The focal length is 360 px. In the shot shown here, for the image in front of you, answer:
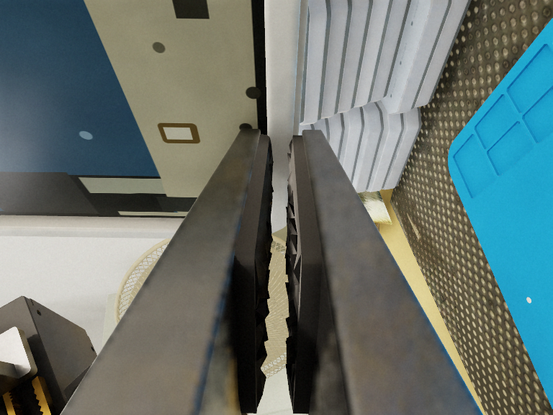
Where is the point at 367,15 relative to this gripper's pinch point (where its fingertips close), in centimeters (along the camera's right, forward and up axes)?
(5.1, 12.8, 10.5)

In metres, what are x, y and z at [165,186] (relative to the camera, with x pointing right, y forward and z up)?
(-0.028, 0.092, 0.005)

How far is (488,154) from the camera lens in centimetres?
20.2

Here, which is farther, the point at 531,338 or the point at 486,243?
the point at 486,243

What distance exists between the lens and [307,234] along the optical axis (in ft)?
0.13

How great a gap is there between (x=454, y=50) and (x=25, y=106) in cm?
23.1

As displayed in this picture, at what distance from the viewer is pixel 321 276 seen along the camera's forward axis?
35mm

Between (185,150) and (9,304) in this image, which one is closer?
(185,150)

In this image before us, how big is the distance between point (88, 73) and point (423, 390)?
0.07 m

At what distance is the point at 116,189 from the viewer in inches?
3.68

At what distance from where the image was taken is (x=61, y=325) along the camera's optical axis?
0.787ft

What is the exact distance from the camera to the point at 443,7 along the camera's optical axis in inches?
7.69

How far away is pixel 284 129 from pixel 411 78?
0.19 meters

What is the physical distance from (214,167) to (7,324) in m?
0.20

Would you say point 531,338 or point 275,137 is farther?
point 531,338

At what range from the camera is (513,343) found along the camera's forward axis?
0.690 feet

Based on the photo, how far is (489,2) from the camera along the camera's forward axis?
188 mm

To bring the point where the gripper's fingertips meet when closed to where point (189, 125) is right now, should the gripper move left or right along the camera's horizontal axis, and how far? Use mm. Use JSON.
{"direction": "left", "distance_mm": 19}

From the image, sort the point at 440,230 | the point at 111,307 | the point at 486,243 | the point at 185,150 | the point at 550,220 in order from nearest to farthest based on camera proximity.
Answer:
1. the point at 185,150
2. the point at 550,220
3. the point at 486,243
4. the point at 440,230
5. the point at 111,307

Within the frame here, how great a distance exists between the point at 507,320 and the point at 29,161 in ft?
0.80

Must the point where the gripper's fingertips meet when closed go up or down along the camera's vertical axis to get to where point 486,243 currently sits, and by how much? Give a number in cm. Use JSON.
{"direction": "down", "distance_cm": 2.5}

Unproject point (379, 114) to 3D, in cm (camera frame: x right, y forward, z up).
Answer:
(7.8, 27.3, 7.0)

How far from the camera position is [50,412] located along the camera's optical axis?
0.17 m

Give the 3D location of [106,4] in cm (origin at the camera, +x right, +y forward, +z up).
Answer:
(-2.5, 5.3, 3.0)

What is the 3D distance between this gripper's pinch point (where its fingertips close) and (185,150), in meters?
0.02

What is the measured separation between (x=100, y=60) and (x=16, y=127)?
2.9cm

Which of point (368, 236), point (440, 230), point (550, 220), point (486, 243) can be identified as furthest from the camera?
point (440, 230)
